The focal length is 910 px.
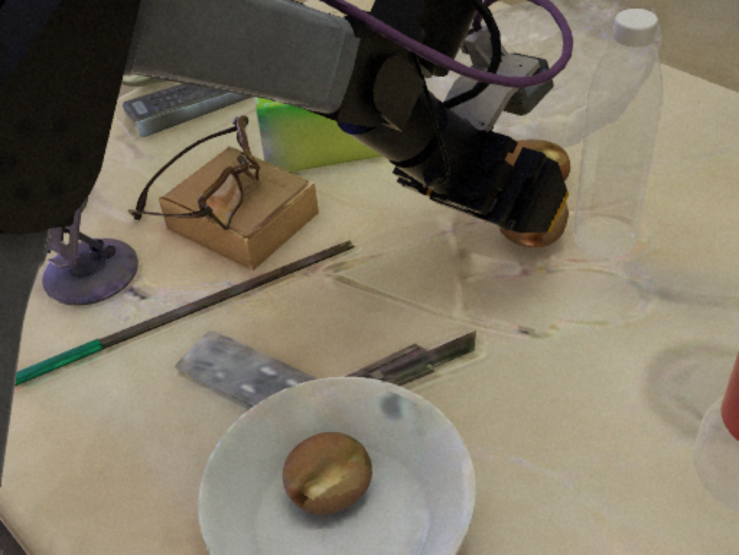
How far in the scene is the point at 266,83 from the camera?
476mm

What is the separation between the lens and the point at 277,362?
70.9 cm

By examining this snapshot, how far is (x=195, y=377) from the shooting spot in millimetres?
703

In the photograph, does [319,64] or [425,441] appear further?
[425,441]

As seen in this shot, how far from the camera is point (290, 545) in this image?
0.594 m

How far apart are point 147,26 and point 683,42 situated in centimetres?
168.4

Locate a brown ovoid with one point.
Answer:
(329,480)

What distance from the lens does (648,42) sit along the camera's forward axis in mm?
643

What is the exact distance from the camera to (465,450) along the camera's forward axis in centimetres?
58.3

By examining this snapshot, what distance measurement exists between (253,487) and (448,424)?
0.455 feet

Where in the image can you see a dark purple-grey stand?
(78, 266)

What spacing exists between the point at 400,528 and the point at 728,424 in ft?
0.716

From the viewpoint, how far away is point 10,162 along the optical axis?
33.9cm

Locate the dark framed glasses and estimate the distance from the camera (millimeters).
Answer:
[211, 201], 763 millimeters

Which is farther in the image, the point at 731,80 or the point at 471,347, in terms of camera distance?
the point at 731,80

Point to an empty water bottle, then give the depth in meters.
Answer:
[627, 169], 0.704 meters

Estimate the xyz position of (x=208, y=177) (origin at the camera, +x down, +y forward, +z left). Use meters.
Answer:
(-0.093, 0.836, 0.148)

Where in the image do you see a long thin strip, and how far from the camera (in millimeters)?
(250, 284), 778 millimeters

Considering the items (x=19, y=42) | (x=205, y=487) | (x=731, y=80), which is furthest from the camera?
(x=731, y=80)

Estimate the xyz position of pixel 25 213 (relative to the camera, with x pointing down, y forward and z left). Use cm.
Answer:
(-2.5, 35.4, 13.4)

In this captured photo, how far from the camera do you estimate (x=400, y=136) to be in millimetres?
615

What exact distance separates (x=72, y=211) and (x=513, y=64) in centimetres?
41.2
